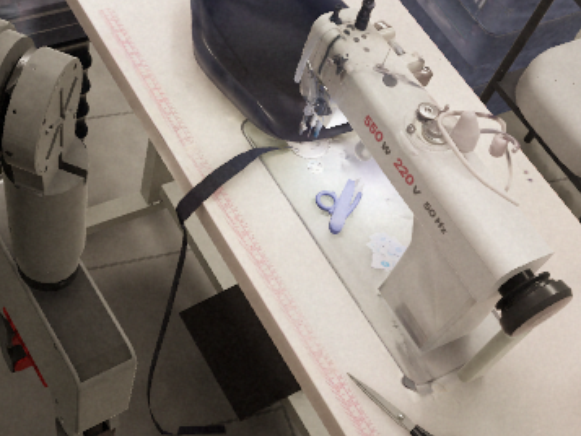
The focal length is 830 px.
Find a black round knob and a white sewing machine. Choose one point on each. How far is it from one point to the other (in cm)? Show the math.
Black round knob: at (541, 290), depth ≈ 92.3 cm
White sewing machine: at (448, 179), depth ≈ 97.6 cm
Gap across the image ≈ 15.8 cm
Depth gap = 97.6 - 92.3 = 5.3 cm
Distance = sqrt(gap across the image^2 + depth gap^2) = sqrt(15.8^2 + 5.3^2) = 16.7 cm
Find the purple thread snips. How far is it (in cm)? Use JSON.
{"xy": [337, 218], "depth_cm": 118.9}
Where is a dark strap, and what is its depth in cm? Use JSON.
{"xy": [199, 192], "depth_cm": 117.7}
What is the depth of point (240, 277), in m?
1.154
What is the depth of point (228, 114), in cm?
126.2
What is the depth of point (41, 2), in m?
1.568
